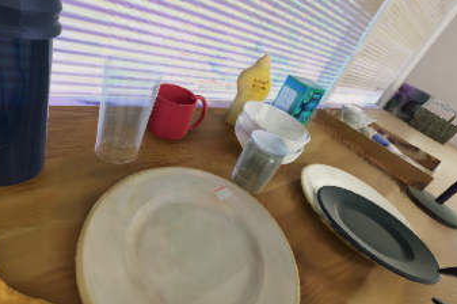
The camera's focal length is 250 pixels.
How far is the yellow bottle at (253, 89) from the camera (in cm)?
59.8
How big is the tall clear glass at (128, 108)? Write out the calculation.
Real size ≈ 15.5 cm
Edges: (123, 162), (134, 57)
Size in the image = √((134 − 123)² + (162 − 57)²) = 106 px
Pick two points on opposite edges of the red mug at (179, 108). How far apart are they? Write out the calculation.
Real size ≈ 10.9 cm
Edges: (169, 139), (186, 88)
Size in the image = √((186 − 169)² + (139 − 88)²) = 54 px
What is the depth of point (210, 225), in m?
0.345
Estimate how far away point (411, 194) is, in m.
0.696
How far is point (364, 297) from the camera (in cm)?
35.5
